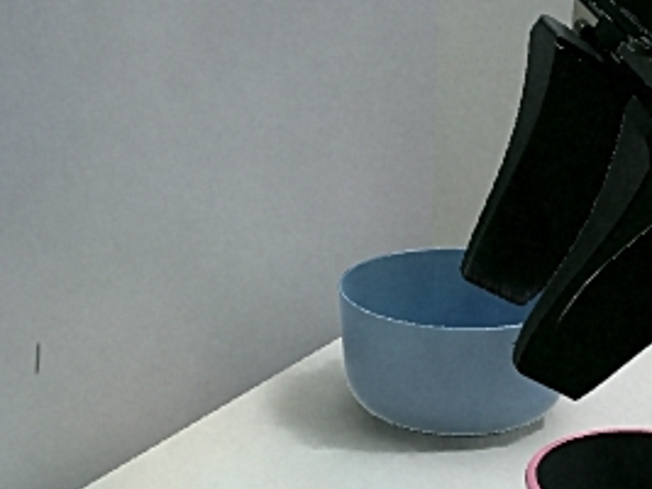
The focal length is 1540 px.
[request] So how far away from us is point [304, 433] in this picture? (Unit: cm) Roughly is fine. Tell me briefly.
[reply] That's 69 cm.
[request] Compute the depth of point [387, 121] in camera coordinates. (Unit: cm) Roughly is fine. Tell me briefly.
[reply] 83 cm or so.
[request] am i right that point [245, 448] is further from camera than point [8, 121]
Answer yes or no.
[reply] Yes
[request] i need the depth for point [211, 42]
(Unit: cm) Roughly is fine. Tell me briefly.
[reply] Approximately 69 cm.
